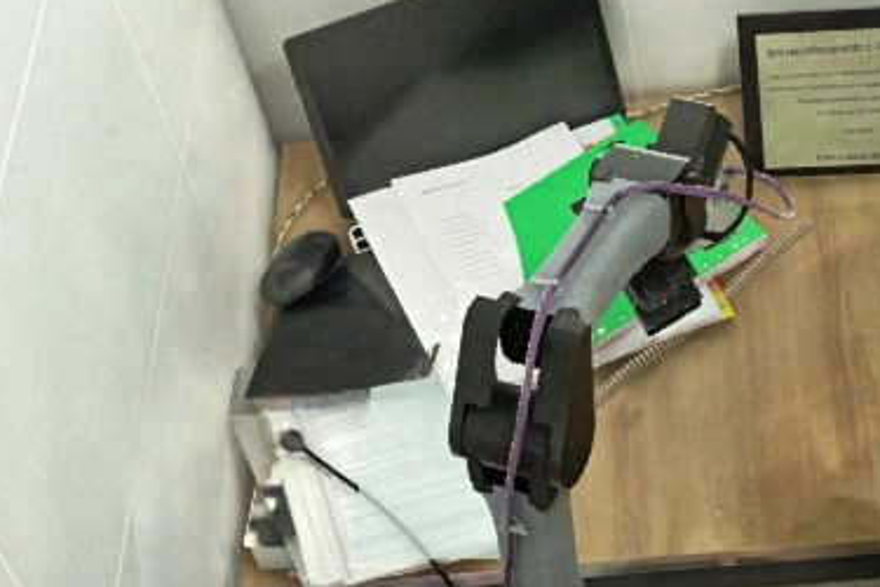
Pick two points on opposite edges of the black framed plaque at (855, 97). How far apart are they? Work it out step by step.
True span ≈ 18.2 cm
Edges: (851, 7), (859, 173)
Span in the image = √((859 − 851)² + (173 − 7)²) = 166 px
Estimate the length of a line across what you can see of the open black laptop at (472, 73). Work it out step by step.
True span ≈ 33.6 cm
Edges: (312, 130), (604, 27)
Span in the image = √((604 − 312)² + (130 − 27)²) = 310 px
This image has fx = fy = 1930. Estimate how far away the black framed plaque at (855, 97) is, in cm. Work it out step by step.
Distance = focal length × true span / span in the image = 1930 × 18.2 / 166 = 211.6 cm
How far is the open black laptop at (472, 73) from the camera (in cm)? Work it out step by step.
Distance = focal length × true span / span in the image = 1930 × 33.6 / 310 = 209.2 cm
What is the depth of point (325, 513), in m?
1.805
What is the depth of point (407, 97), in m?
2.072
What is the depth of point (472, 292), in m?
1.952
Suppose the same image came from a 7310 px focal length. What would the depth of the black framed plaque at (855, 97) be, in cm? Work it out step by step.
Distance = focal length × true span / span in the image = 7310 × 18.2 / 166 = 801.5 cm
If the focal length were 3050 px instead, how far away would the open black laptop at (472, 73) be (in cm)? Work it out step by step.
Distance = focal length × true span / span in the image = 3050 × 33.6 / 310 = 330.6 cm
